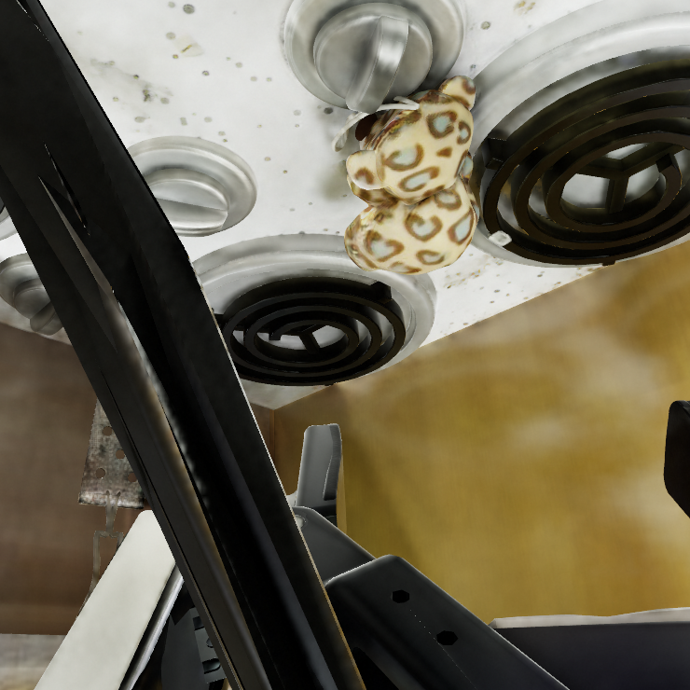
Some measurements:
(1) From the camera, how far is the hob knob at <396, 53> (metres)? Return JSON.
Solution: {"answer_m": 0.20}
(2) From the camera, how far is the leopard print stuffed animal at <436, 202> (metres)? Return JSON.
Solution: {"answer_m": 0.23}
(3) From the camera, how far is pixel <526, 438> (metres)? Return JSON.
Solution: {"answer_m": 0.34}
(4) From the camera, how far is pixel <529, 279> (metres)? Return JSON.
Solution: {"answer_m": 0.35}
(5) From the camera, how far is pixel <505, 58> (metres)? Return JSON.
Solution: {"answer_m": 0.22}
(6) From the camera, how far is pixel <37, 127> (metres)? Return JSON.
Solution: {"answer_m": 0.02}
